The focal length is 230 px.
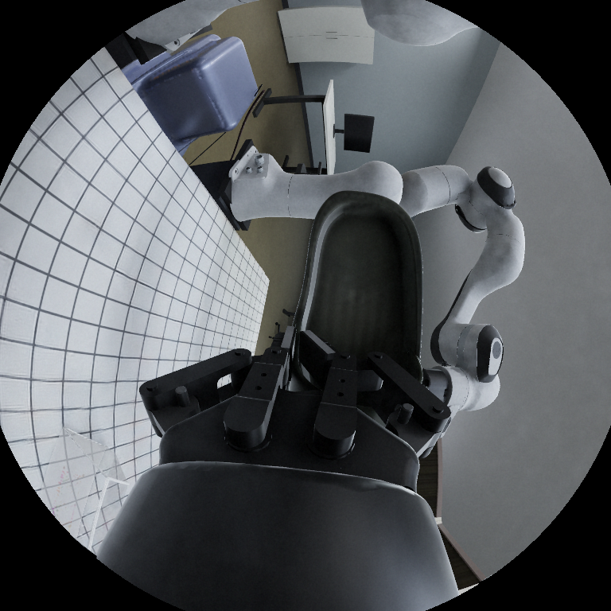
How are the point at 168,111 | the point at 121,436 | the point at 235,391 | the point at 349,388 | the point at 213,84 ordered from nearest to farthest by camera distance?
1. the point at 349,388
2. the point at 235,391
3. the point at 121,436
4. the point at 213,84
5. the point at 168,111

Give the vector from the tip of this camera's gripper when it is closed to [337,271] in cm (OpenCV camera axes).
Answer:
(2.8, -5.1, 1.3)

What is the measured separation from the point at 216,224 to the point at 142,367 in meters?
0.34

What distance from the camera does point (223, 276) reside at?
0.54m

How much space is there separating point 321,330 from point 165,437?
0.13m

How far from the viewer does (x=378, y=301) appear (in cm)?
16.8

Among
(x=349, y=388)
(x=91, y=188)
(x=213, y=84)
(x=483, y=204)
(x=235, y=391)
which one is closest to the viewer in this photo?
(x=349, y=388)

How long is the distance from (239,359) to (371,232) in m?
0.13

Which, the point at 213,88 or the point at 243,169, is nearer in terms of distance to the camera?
the point at 213,88

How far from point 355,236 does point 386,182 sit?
28.3 cm

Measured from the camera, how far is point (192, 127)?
35.6 centimetres

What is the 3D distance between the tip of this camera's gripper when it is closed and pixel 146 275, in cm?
28.7

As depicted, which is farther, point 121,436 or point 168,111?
point 168,111

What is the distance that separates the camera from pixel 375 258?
0.17 meters

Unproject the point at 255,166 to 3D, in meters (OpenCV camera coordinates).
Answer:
(-0.123, -0.343, 0.477)

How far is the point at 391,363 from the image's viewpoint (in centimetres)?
10.8

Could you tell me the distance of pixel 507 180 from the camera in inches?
12.47

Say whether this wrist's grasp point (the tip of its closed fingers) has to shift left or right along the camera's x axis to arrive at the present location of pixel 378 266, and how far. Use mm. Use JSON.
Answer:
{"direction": "right", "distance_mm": 60}

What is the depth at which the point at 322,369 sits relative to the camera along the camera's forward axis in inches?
4.76

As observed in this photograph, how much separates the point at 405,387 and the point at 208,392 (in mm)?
87

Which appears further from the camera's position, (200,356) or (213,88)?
(200,356)

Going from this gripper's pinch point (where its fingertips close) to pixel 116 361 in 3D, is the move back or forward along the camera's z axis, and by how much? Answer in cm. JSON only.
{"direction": "forward", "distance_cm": 8.5}

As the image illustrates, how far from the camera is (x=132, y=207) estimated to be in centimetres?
23.0

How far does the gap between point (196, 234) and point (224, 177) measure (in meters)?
0.19

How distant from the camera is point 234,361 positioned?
101 millimetres

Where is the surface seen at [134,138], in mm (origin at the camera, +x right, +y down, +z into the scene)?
(-234, -229, 184)

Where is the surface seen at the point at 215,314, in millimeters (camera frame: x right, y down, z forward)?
(-223, 23, 527)
